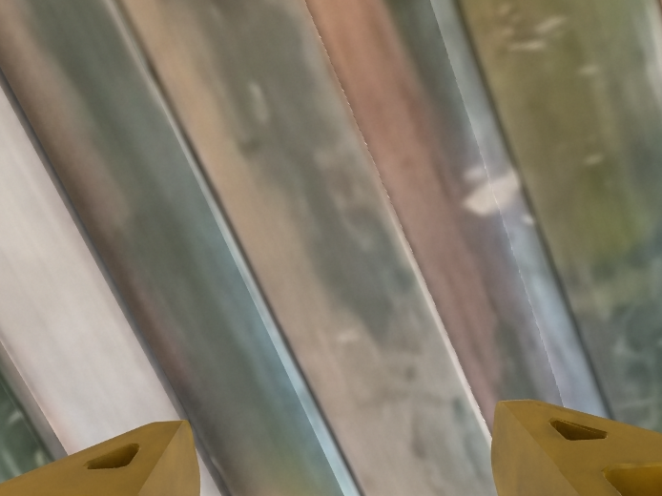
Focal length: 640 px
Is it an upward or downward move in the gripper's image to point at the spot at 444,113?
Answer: up
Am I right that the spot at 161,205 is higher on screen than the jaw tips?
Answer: yes
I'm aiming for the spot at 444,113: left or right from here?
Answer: right
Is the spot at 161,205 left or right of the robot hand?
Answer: left
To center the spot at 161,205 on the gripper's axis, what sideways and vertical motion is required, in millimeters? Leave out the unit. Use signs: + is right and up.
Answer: -52, -19
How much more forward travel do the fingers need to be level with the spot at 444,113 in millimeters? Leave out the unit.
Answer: 116
